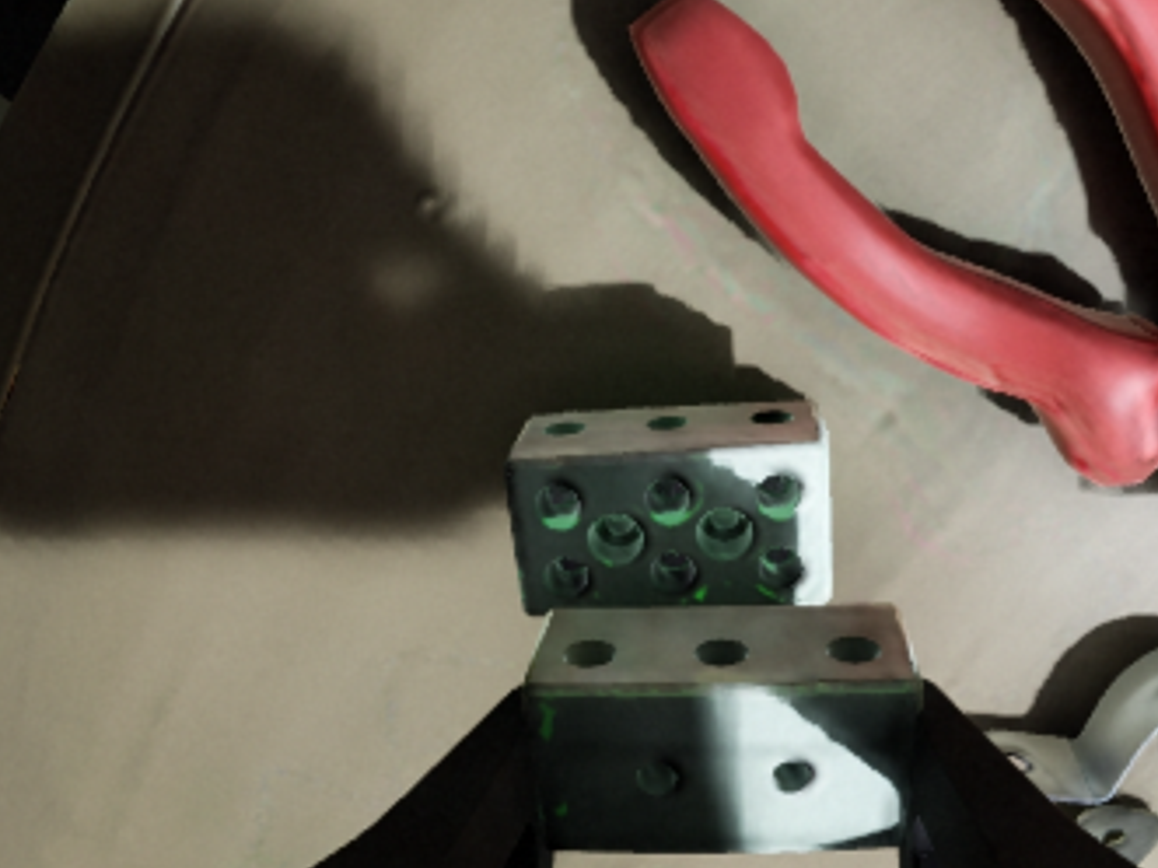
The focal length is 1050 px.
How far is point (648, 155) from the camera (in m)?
0.138
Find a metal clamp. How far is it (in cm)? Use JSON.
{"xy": [1054, 768], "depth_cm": 16.1}
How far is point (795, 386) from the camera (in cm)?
14.9
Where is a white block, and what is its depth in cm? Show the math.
Position in the image: (596, 691)
Edges: (528, 734), (916, 726)
Span in pixels = sqrt((916 - 528)^2 + (734 - 726)^2) = 388 px
True span: about 3.6 cm
Depth = focal length * true span / span in pixels = 1050 * 3.6 / 388 = 9.7 cm
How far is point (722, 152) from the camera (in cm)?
11.7
